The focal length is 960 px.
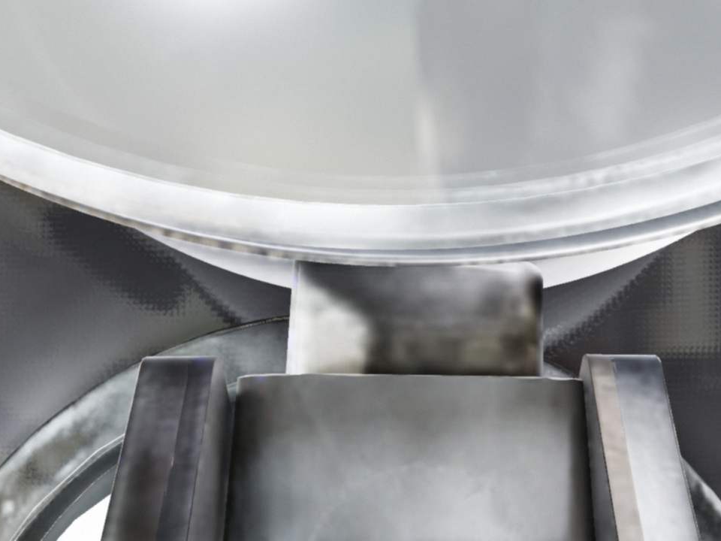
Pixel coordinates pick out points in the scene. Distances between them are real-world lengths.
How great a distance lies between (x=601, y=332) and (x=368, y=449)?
0.402ft

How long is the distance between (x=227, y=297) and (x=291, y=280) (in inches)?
2.66

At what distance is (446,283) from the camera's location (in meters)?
0.099

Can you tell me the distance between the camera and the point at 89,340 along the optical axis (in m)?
0.206

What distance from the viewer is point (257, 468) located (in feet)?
0.298

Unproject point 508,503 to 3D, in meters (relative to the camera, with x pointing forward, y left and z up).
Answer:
(0.086, -0.013, -0.021)

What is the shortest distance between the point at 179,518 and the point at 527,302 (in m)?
0.042

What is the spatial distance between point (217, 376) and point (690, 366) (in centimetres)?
13.5

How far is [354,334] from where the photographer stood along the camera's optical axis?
9.6cm

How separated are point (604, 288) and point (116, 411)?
105 millimetres

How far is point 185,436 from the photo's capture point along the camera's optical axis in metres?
0.085

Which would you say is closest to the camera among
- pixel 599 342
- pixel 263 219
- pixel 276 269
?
pixel 263 219

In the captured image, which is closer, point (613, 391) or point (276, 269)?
point (613, 391)

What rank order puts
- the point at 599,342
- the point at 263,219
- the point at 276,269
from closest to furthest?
the point at 263,219, the point at 276,269, the point at 599,342

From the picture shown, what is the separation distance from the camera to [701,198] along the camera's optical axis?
83mm

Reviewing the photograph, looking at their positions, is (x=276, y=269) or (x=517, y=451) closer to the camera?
(x=517, y=451)

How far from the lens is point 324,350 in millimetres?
95

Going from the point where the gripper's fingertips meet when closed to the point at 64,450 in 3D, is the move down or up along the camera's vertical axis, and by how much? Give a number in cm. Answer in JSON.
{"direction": "down", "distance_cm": 2.3}

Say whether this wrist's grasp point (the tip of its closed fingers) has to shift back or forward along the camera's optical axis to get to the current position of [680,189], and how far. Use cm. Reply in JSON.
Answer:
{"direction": "back", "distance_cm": 1.8}

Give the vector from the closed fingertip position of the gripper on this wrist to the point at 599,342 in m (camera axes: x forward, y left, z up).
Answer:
(0.100, -0.046, -0.002)

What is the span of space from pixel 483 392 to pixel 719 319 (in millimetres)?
127

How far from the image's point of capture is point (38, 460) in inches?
7.83

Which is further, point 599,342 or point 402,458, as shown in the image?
point 599,342

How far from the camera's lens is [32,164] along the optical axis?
86 mm

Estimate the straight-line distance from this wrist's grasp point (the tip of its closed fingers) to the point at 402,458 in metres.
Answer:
0.013

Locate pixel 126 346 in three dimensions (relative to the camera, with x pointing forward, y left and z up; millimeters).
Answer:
(205, 50, -16)

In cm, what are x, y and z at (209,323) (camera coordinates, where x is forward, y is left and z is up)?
(20.5, 3.2, -1.1)
